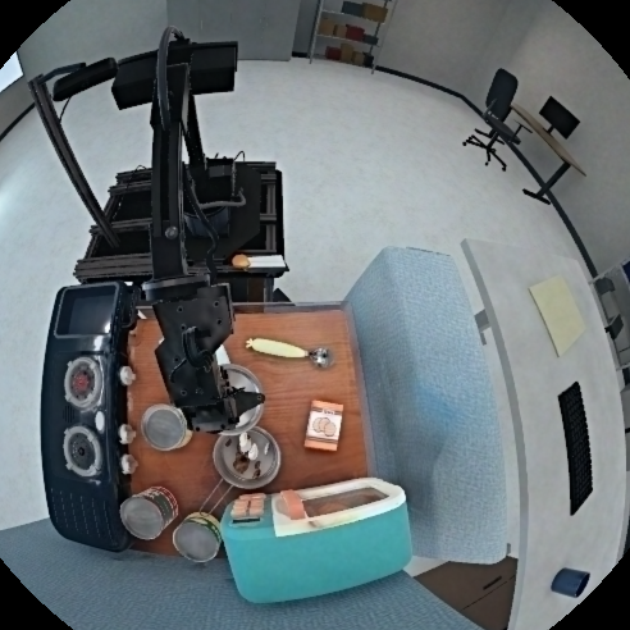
the black rectangular slab located at (574, 446) to the tomato sauce can located at (151, 502) straight line:
88.7 centimetres
distance between the spot at (350, 608) and the black toy stove located at (82, 476):
41.1 centimetres
the round metal container located at (223, 464) / the spot at (104, 345) distance:
26.8 centimetres
lens-to-black rectangular slab located at (574, 446) distance:
40.6 centimetres
the spot at (420, 497) range from camera:
35.8 centimetres
the black toy stove located at (82, 476) depth (from camera):
25.7 centimetres
